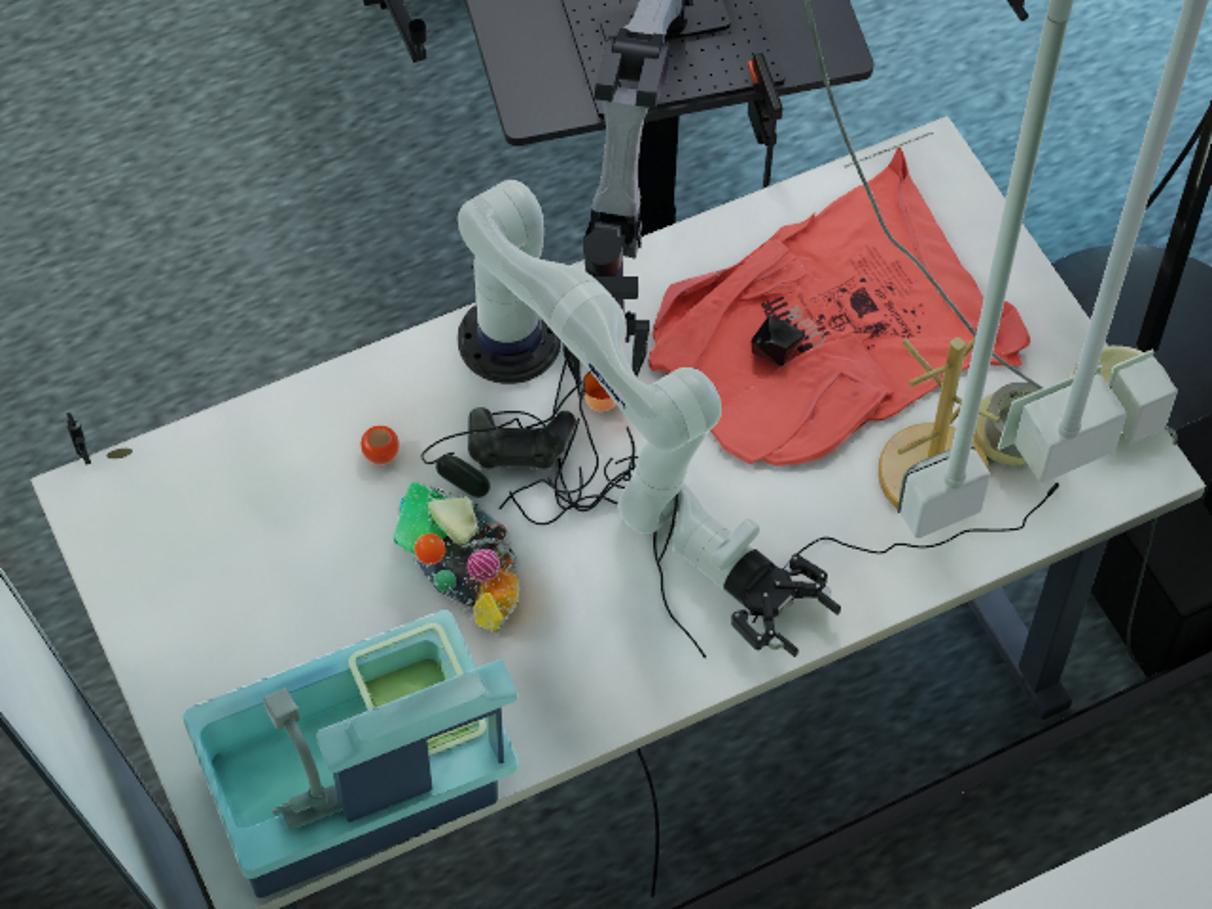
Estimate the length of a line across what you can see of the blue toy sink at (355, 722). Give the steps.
True span ~ 27.4 cm
Edge pixels: (329, 653), (401, 840)
Span in the image = sqrt((401 - 329)**2 + (840 - 653)**2) = 200 px
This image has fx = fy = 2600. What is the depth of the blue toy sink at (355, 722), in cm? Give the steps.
Depth = focal length * true span / span in the image = 2600 * 27.4 / 200 = 356.2 cm
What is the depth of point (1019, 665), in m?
4.497
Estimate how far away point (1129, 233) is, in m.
3.028
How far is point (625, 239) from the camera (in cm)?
386.4
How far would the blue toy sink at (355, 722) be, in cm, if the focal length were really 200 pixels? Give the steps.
Depth = focal length * true span / span in the image = 200 * 27.4 / 200 = 27.4 cm
